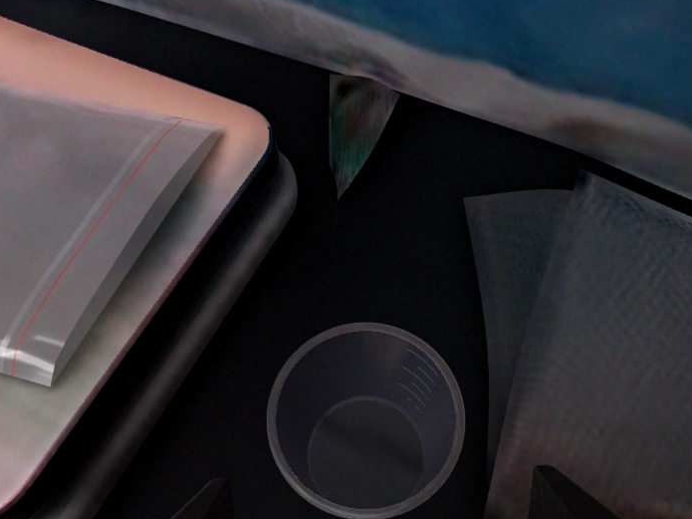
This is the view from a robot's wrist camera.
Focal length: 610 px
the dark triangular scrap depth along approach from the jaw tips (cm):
12.2
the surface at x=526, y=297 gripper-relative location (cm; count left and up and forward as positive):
-4.3, 0.3, 7.3
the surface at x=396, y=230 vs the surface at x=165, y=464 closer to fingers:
surface at x=165, y=464
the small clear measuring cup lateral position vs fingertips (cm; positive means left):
1.1
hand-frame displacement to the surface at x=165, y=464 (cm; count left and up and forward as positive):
5.3, -2.8, 4.1
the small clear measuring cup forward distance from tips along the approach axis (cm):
4.9
